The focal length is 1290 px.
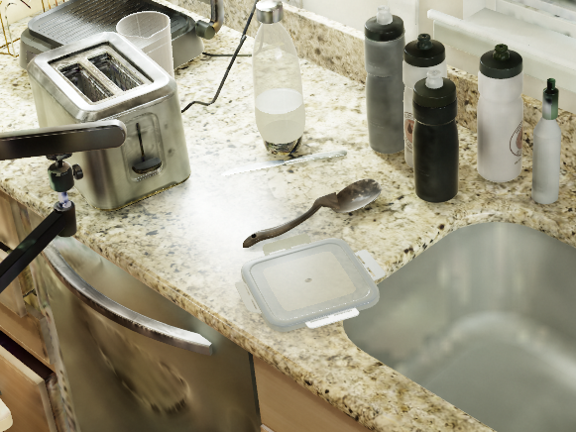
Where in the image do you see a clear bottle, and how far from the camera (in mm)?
(280,66), 2143 mm

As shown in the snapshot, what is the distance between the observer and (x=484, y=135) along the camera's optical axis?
208.2 centimetres

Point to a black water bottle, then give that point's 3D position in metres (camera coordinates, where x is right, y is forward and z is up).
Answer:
(438, 156), at (0.237, 2.035, 0.094)

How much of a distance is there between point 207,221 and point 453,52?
52.4cm

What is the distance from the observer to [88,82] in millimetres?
2204

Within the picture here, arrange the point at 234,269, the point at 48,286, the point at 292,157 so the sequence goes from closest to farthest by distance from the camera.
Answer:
the point at 234,269 < the point at 292,157 < the point at 48,286

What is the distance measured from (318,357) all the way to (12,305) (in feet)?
2.84

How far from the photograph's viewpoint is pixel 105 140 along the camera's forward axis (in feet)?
5.15

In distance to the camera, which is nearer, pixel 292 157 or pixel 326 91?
pixel 292 157

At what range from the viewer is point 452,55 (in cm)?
223.7

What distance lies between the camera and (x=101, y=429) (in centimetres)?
254.6

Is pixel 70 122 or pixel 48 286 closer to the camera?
pixel 70 122

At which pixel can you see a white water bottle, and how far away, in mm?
(494, 165), 2104 mm

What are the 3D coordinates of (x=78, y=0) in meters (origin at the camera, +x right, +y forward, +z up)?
(-0.426, 2.615, 0.439)

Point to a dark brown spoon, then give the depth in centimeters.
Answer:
[366,188], 212.3 centimeters

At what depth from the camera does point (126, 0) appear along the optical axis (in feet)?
8.52

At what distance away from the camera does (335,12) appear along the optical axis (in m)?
2.41

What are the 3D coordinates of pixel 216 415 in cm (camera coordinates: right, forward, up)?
(-11.8, 213.2, -32.9)

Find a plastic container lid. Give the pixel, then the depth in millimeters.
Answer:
[327,262], 1979 millimeters

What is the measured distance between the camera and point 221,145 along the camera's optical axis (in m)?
2.29

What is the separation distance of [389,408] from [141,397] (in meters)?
0.73

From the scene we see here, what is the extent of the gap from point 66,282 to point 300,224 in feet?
1.37
